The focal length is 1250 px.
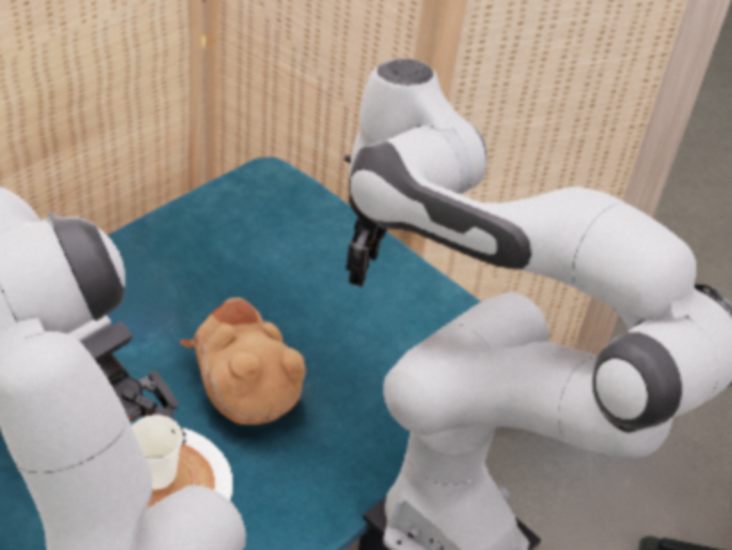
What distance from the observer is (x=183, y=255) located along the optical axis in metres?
2.162

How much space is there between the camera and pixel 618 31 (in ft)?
6.949

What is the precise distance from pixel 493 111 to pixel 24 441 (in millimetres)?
1177

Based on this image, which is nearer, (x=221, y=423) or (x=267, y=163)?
(x=221, y=423)

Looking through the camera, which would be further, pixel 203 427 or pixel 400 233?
pixel 400 233

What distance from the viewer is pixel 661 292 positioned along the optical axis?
1296 millimetres

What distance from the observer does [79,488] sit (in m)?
1.198

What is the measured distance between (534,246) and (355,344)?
0.732 metres

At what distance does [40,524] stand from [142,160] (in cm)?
101.0

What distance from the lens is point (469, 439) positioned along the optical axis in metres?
1.636

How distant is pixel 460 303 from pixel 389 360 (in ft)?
0.626

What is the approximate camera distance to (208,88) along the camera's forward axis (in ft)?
8.472

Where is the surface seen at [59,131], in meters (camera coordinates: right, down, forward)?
(-0.549, -0.257, 2.368)

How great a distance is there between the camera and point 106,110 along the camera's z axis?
2432 mm

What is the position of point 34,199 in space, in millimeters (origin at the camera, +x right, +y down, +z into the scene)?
(-607, -136, 2413)

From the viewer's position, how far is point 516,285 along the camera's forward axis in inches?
98.42

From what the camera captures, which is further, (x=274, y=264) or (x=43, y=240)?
(x=274, y=264)
